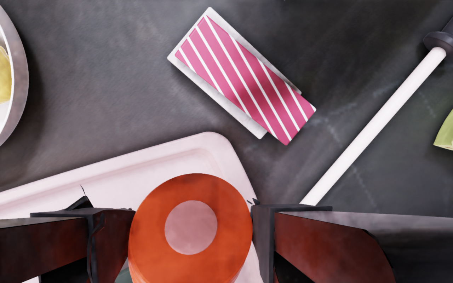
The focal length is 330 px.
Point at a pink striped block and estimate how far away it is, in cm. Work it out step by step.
Location: (234, 65)
Endpoints: (187, 32), (299, 129)
Size in pixels = √((299 - 187)² + (129 - 32)²) = 148 px
True size ≈ 7.8 cm
Distance = focal length · true size / size in pixels = 330 · 7.8 / 148 = 17.4 cm
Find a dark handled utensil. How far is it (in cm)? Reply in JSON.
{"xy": [443, 43], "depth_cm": 18.6}
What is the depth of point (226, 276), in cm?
9.3
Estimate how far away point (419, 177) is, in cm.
22.3
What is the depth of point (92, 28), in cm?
19.0
